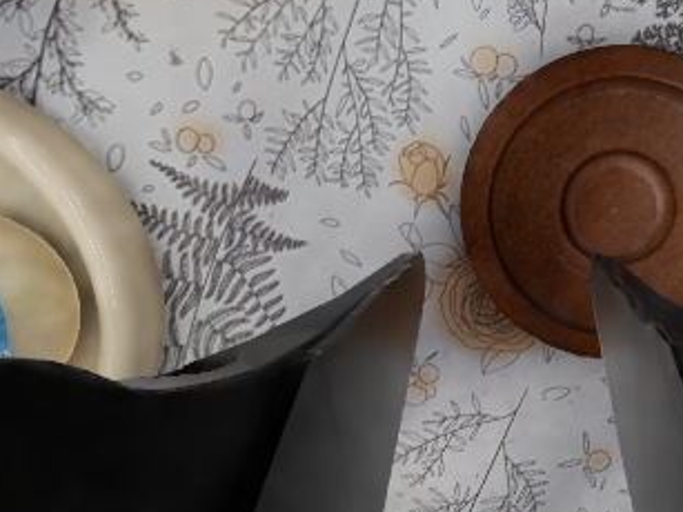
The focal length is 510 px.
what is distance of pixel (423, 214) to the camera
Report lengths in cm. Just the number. 18.9
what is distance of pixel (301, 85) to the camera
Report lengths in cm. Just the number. 19.0
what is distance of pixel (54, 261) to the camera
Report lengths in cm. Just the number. 22.3
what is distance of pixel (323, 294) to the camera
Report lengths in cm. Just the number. 21.2
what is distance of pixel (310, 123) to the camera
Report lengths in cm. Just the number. 19.3
